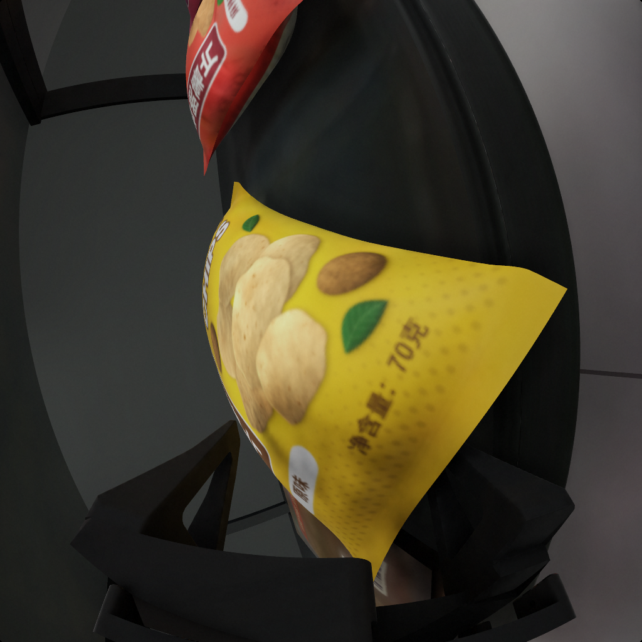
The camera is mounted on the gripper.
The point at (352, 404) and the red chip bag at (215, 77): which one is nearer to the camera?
The point at (352, 404), I think.
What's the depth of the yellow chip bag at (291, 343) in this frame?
10.6 cm or so.
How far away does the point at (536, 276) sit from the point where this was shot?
Estimated at 6.3 cm.
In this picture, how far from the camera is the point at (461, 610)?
About 6.4 cm from the camera.
